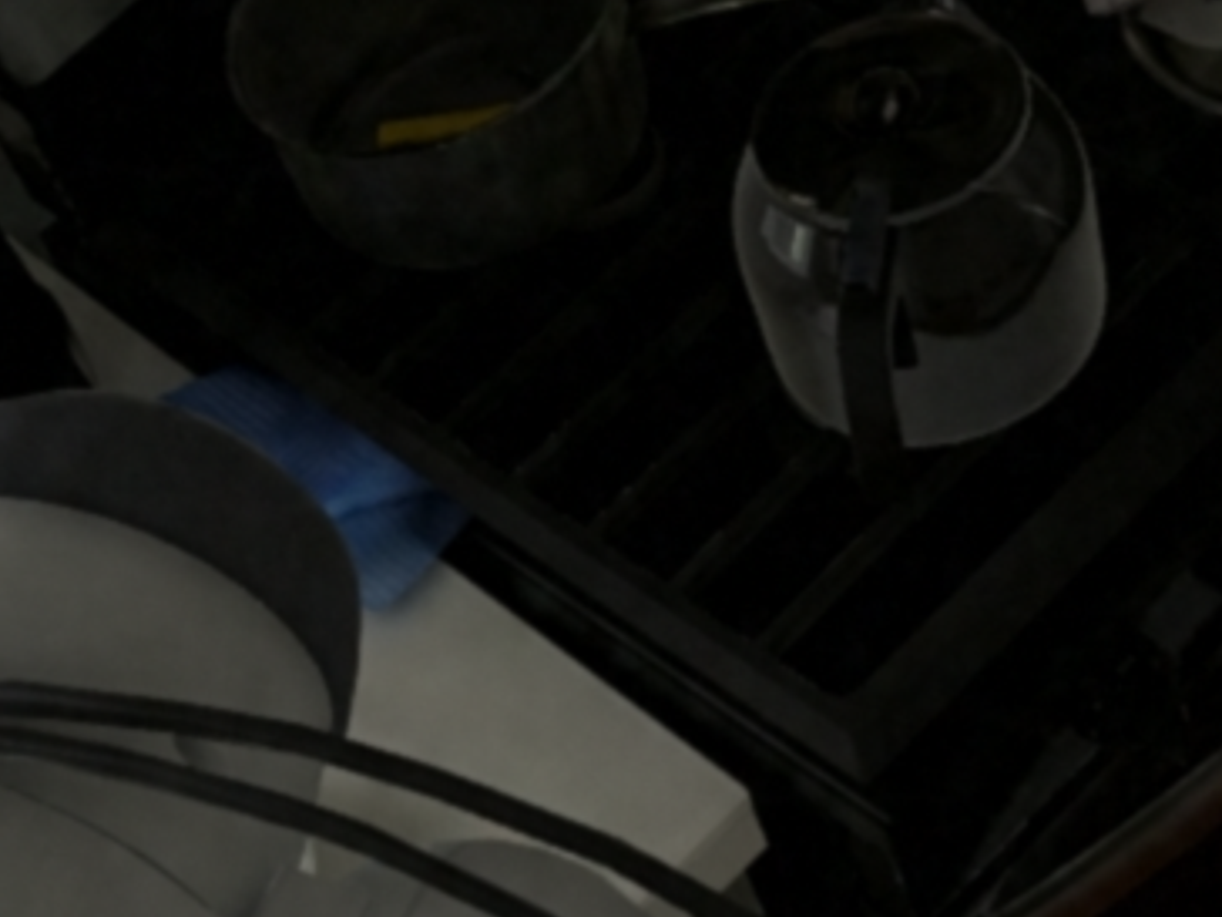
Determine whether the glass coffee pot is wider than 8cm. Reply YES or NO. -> YES
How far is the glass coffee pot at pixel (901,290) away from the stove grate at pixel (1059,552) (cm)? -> 12.9cm
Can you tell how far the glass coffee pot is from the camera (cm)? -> 115.3cm
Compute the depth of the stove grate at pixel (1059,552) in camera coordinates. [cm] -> 119.1cm
